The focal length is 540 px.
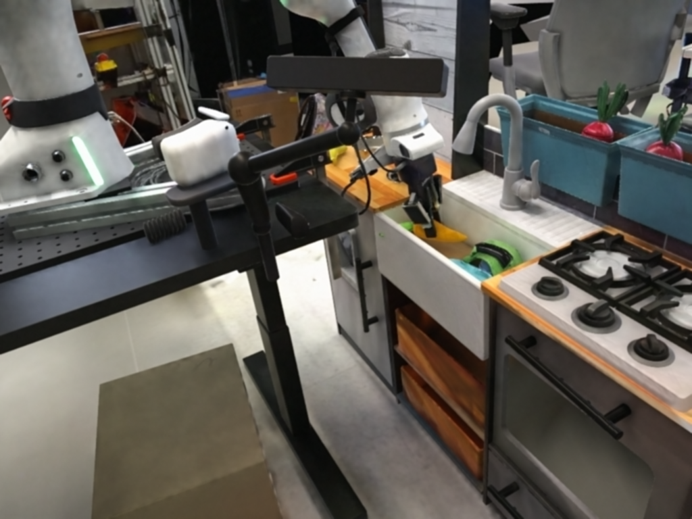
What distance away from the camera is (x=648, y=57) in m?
1.800

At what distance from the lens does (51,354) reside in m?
1.750

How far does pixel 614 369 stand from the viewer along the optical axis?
65.4 centimetres

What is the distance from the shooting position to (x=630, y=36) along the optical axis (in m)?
1.733

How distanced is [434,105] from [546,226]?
1.387 ft

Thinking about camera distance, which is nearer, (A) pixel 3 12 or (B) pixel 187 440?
(A) pixel 3 12

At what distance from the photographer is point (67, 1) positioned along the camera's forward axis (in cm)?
72.6

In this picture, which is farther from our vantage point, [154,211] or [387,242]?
[387,242]

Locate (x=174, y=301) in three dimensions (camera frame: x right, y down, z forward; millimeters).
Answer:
(-611, 148, 1929)

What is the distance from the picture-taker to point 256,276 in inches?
41.43

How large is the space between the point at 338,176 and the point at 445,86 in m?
0.761

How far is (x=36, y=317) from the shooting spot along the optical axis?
0.650m

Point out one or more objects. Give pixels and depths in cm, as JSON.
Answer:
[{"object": "carrot plushie", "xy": [452, 236], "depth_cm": 104.6}, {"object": "tap lever", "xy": [527, 195], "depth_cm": 96.8}, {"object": "stove knob", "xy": [601, 309], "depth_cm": 69.9}, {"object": "white rounded gadget", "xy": [191, 150], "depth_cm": 66.0}, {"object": "grey tap", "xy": [467, 131], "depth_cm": 93.6}]

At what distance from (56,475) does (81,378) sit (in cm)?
35.7

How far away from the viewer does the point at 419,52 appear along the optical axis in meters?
1.203

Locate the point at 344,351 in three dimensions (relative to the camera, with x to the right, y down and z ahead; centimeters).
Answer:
(-0.3, 27.2, 159.2)

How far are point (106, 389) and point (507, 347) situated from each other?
0.852m

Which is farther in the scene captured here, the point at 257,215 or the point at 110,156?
the point at 110,156
